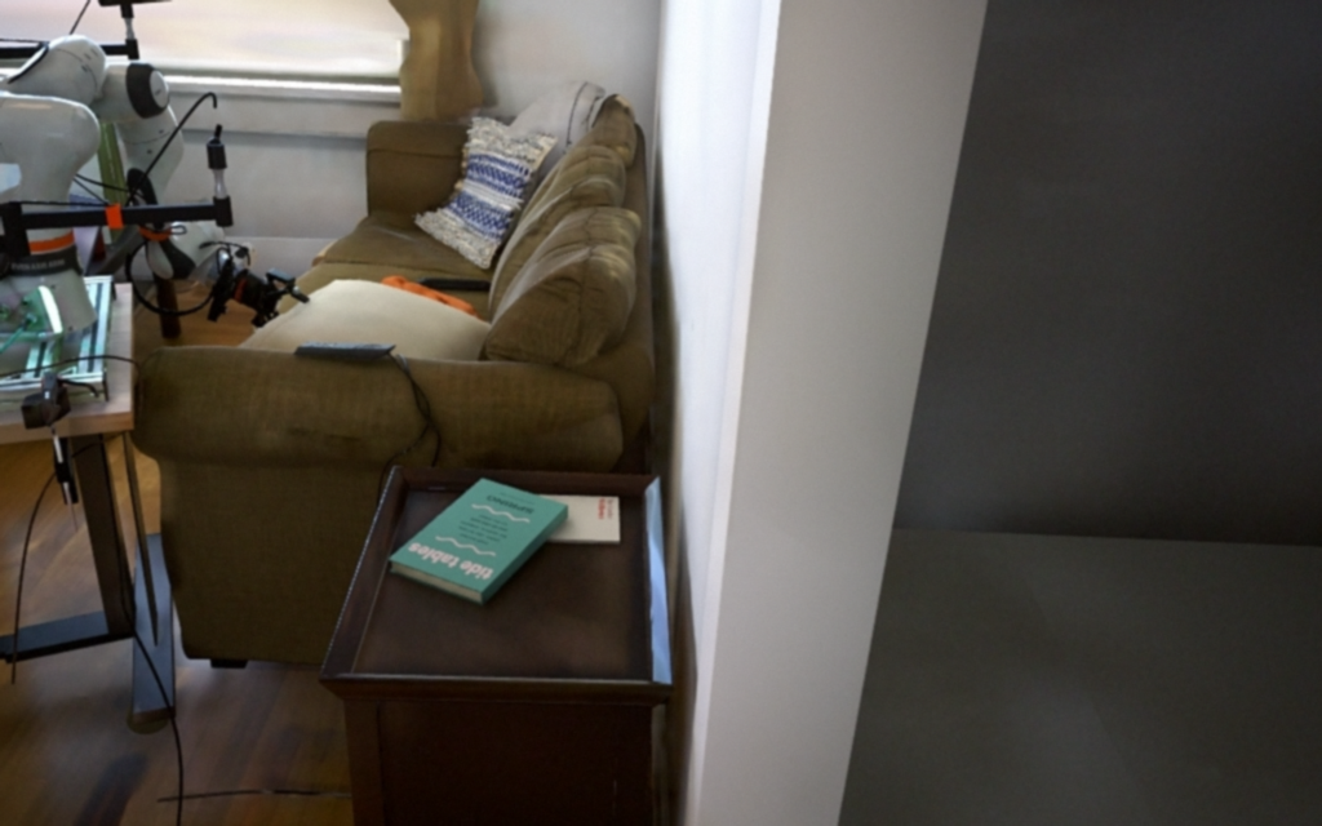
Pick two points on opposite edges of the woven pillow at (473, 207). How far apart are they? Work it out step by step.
True size ≈ 39.0 cm
Endpoints: (451, 246), (515, 138)
Size in the image = sqrt((515 - 451)^2 + (246 - 138)^2) = 126 px
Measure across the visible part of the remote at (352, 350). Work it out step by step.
True size ≈ 17.6 cm
Endpoints: (295, 349), (389, 352)
Size in the image = sqrt((389 - 295)^2 + (352 - 349)^2) = 94 px
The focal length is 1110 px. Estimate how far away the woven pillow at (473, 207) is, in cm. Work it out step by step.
Depth = focal length * true size / size in the image = 1110 * 39.0 / 126 = 343.6 cm
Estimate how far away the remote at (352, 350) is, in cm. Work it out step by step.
Depth = focal length * true size / size in the image = 1110 * 17.6 / 94 = 207.8 cm
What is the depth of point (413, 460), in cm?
197.6
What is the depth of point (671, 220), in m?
2.485
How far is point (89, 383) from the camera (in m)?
1.762
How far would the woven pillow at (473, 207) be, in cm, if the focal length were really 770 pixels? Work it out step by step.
Depth = focal length * true size / size in the image = 770 * 39.0 / 126 = 238.3 cm
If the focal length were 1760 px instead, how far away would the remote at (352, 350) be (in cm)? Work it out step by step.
Depth = focal length * true size / size in the image = 1760 * 17.6 / 94 = 329.5 cm
